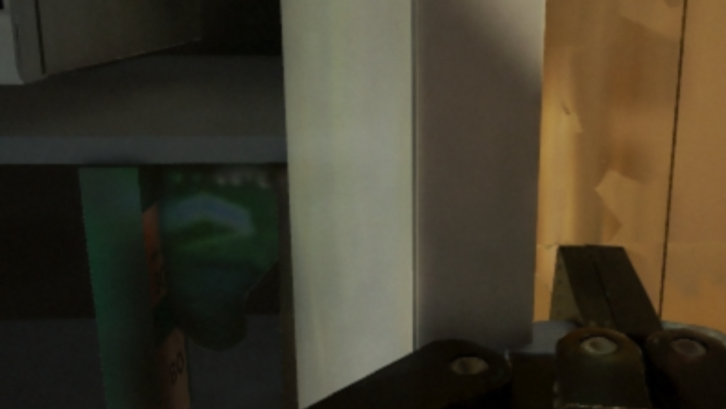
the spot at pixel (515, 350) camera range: 13.0 cm
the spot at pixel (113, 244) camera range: 60.2 cm
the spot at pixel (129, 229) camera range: 59.9 cm
